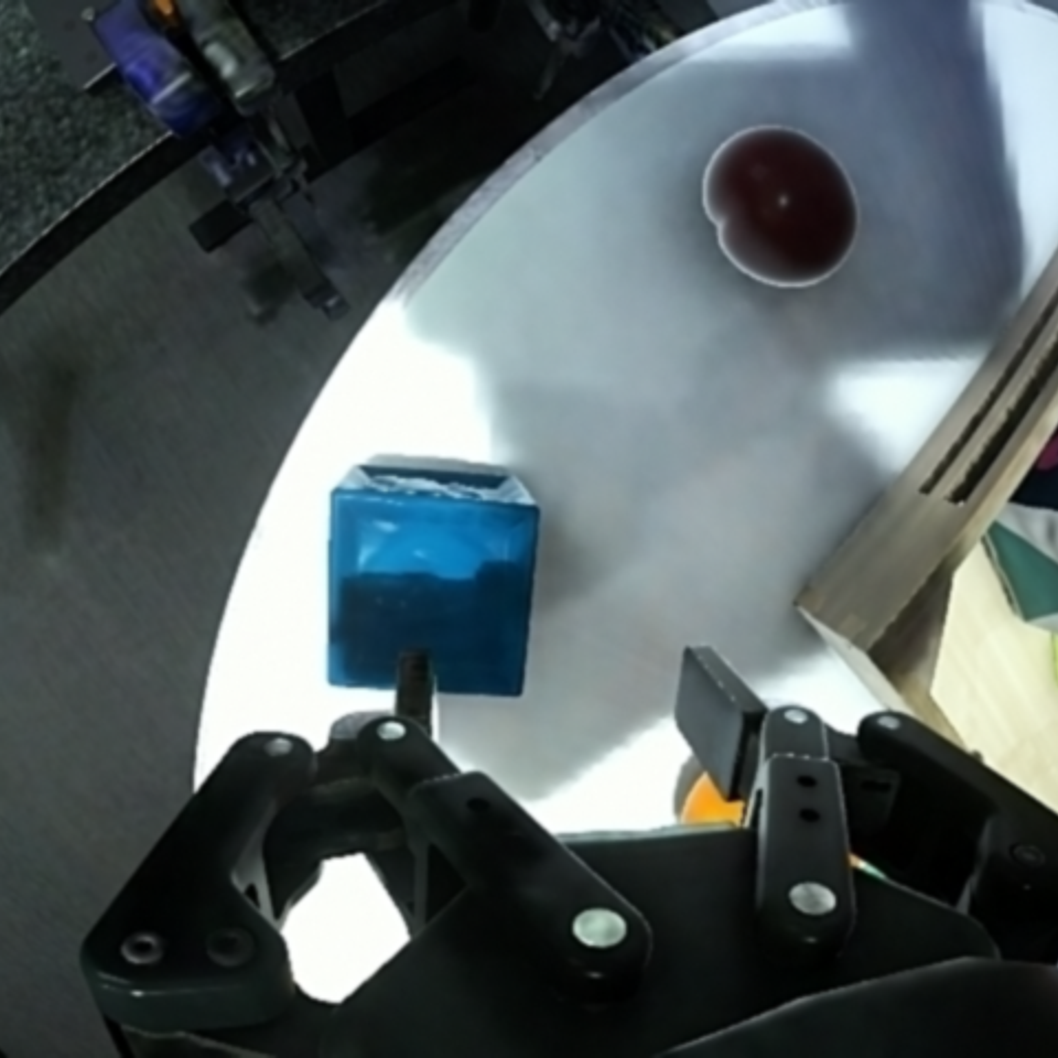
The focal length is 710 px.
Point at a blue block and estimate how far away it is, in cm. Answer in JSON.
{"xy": [424, 543], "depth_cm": 18.6}
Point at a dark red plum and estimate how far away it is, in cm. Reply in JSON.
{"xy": [803, 188], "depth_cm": 16.9}
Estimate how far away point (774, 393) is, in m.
0.232
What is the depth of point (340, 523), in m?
0.181
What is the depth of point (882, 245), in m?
0.221
